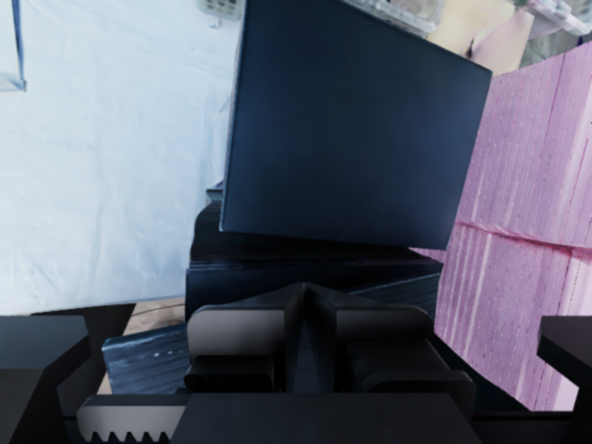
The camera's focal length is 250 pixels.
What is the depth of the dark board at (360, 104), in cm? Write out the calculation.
True span ~ 16.1 cm
Opposite edges: (345, 242), (371, 14)
Apparent span = sqrt((371 - 345)**2 + (242 - 14)**2) = 229 px
Depth = focal length * true span / apparent span = 250 * 16.1 / 229 = 17.6 cm
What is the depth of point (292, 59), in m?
0.157
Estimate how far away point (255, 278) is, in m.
0.156
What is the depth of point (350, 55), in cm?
16.8
